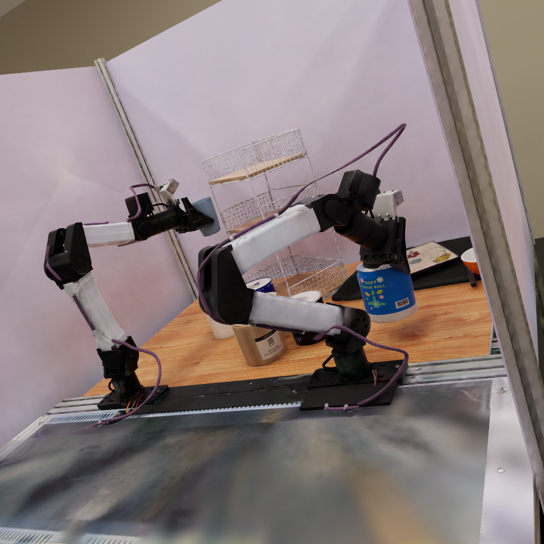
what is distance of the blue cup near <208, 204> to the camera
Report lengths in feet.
5.2

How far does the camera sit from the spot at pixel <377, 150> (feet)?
5.5

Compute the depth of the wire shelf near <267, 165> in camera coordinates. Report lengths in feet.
4.9

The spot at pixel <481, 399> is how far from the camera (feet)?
2.8

